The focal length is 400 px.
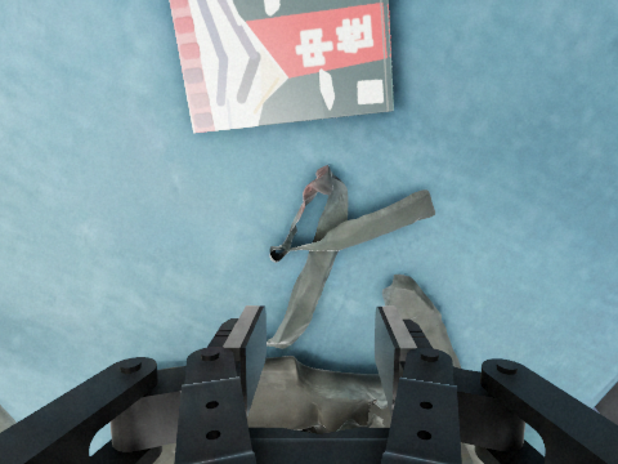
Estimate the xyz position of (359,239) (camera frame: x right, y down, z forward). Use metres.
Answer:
(0.042, 0.006, 0.329)

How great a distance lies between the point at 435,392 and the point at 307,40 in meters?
0.252

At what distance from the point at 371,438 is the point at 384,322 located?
57 mm

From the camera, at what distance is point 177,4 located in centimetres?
27.1

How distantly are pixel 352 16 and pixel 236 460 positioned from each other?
0.898 feet

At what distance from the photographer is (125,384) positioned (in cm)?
9.6

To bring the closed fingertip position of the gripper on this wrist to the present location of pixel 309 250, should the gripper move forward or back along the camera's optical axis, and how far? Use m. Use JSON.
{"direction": "forward", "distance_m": 0.196}

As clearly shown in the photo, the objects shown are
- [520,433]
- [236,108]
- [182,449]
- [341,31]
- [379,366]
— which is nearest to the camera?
[182,449]

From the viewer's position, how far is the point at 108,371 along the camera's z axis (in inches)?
4.01

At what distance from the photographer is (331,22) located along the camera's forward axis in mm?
268

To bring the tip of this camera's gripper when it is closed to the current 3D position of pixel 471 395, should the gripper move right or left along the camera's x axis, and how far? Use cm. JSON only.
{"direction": "right", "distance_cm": 3.6}

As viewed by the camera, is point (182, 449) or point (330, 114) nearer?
point (182, 449)

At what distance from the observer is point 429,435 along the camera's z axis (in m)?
0.070

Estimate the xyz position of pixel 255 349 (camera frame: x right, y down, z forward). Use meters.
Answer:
(-0.017, 0.038, 0.132)

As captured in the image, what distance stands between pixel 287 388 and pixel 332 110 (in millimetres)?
241

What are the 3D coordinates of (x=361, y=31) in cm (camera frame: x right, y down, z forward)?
(3.5, -13.4, 26.9)

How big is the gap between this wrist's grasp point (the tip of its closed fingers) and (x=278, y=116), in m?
0.190

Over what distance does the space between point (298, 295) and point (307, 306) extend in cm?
1.4

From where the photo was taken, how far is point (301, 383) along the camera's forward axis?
365mm

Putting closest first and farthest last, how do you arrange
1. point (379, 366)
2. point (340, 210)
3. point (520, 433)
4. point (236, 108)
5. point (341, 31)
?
point (520, 433), point (379, 366), point (341, 31), point (236, 108), point (340, 210)

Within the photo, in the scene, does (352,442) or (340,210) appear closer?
(352,442)

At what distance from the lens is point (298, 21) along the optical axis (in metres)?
0.270

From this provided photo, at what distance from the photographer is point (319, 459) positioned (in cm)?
7.3

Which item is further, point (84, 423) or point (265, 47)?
point (265, 47)

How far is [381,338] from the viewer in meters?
0.137

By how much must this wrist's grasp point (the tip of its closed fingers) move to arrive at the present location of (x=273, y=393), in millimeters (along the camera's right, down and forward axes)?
(-36, 107, 216)

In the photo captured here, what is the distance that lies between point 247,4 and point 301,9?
0.036m
